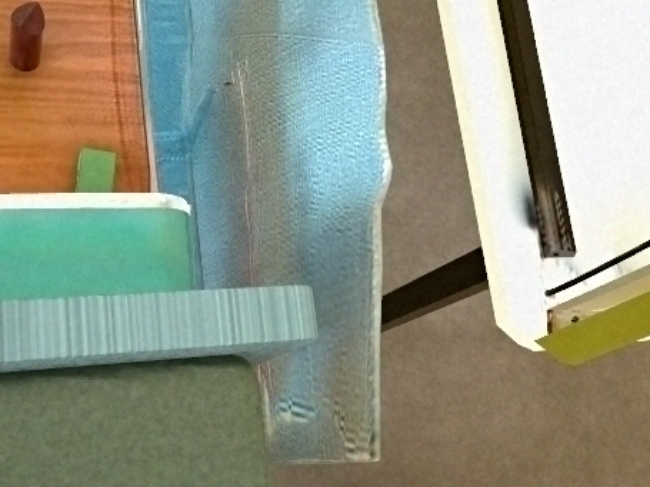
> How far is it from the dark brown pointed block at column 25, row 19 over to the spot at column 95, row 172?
About 13.4 centimetres.
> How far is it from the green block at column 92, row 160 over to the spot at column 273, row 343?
About 34.9 centimetres.
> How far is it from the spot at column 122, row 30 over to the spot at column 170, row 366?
About 45.9 centimetres.
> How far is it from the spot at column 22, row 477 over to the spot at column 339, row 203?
About 43.5 centimetres.
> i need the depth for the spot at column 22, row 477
About 39.0 centimetres.
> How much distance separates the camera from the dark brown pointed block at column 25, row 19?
About 68.1 centimetres.
